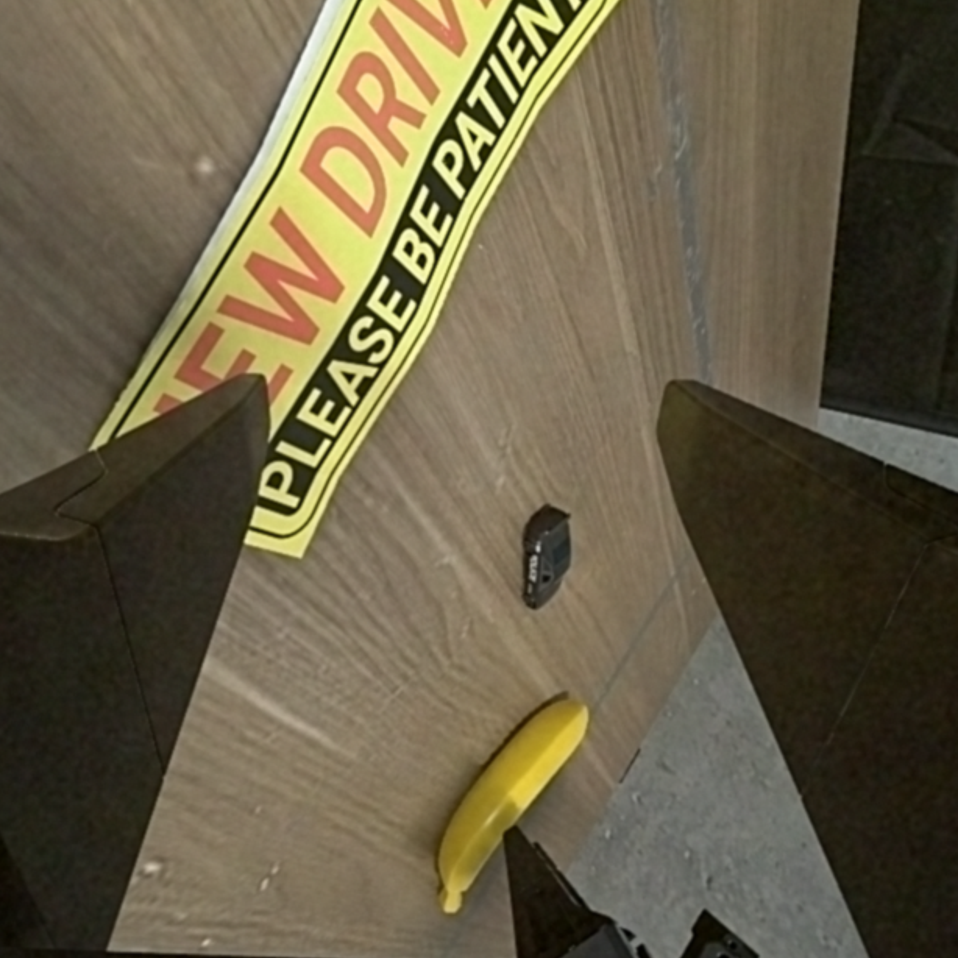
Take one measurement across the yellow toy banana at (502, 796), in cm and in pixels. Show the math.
Physical span ~ 15.0 cm
Endpoints: (443, 878), (573, 700)
Span in the image = sqrt((573 - 443)**2 + (878 - 700)**2) = 220 px
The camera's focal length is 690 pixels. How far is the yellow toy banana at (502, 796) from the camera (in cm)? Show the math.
Distance from the camera = focal length * physical span / span in the image = 690 * 15.0 / 220 = 47.0 cm
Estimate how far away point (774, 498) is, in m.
0.080
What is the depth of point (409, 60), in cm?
22.9
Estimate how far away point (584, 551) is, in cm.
47.9
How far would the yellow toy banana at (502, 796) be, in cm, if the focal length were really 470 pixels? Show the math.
Distance from the camera = focal length * physical span / span in the image = 470 * 15.0 / 220 = 32.0 cm
